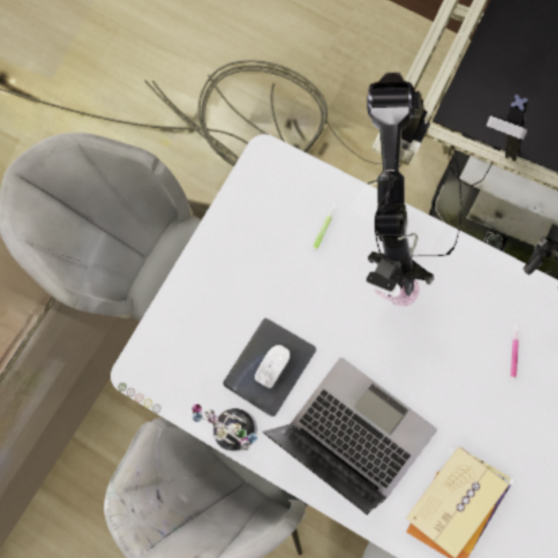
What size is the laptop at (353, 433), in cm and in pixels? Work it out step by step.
Real size ≈ 29.4 cm
Endpoints: (308, 398), (405, 474)
Size in pixels = √((405 - 308)² + (474 - 398)²) = 123 px
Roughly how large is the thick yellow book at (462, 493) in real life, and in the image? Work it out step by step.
Real size ≈ 20.5 cm
Endpoints: (429, 538), (483, 465)
Size in pixels = √((483 - 429)² + (538 - 465)²) = 91 px
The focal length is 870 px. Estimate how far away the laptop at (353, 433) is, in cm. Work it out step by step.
Distance from the camera = focal length × real size / size in pixels = 870 × 29.4 / 123 = 208.0 cm
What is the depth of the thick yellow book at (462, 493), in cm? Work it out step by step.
Distance from the camera = focal length × real size / size in pixels = 870 × 20.5 / 91 = 196.0 cm
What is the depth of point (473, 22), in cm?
228.3
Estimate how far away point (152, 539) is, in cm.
200.2
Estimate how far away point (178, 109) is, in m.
3.136
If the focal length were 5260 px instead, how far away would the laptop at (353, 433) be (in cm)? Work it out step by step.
Distance from the camera = focal length × real size / size in pixels = 5260 × 29.4 / 123 = 1257.3 cm
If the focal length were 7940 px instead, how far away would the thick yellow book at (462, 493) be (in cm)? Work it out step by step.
Distance from the camera = focal length × real size / size in pixels = 7940 × 20.5 / 91 = 1788.7 cm
